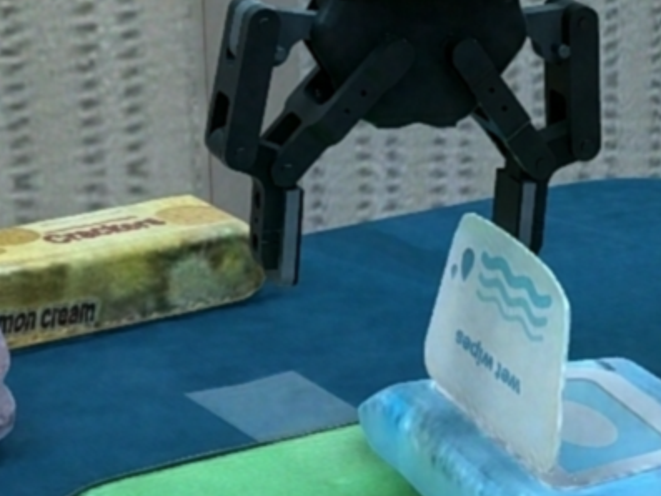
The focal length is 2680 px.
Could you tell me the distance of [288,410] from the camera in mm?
1156

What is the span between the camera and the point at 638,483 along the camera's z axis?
97.7cm

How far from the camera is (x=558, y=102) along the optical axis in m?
1.016

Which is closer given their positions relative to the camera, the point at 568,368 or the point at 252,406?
the point at 568,368

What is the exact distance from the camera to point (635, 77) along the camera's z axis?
1.843m

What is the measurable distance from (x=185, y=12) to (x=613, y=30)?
0.338 meters

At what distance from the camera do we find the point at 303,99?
977 millimetres

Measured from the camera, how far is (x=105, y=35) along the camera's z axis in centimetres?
161.8

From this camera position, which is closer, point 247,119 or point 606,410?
point 247,119

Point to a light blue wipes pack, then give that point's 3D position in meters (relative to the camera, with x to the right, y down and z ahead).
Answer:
(550, 436), at (0.080, 0.068, 0.968)

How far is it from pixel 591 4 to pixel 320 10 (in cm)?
87.0

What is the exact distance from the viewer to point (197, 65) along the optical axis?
1644mm

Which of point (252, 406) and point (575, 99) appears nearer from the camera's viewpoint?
point (575, 99)

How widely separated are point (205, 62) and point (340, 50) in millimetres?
690

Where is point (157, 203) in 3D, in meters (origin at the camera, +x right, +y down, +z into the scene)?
(-0.084, -0.022, 1.312)

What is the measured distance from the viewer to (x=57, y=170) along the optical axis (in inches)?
64.24

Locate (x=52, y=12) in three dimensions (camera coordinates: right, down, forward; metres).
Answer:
(-0.165, -0.140, 1.602)

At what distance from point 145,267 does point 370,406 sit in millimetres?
202
